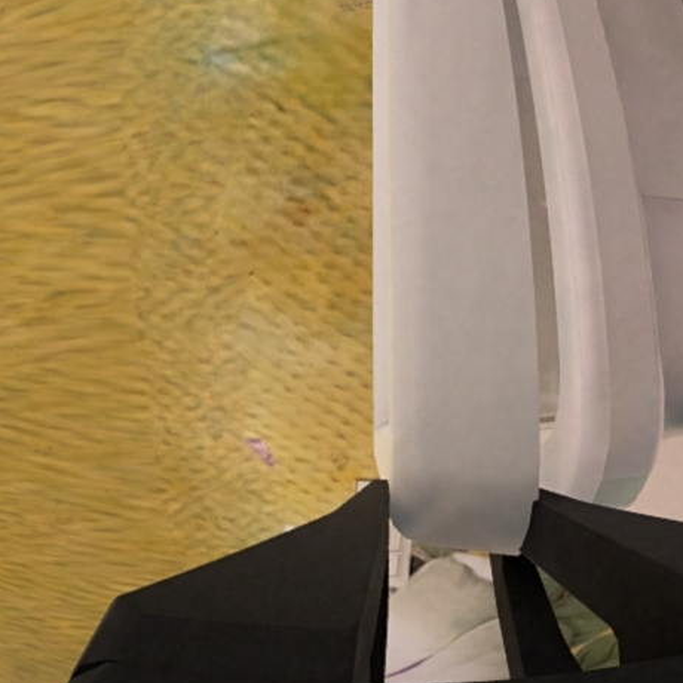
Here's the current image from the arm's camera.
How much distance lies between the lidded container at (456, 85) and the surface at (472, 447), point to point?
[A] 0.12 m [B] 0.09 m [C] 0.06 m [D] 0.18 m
C
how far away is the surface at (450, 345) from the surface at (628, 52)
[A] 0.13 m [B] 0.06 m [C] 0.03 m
B
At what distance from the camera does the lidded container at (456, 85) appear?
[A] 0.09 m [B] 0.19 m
A
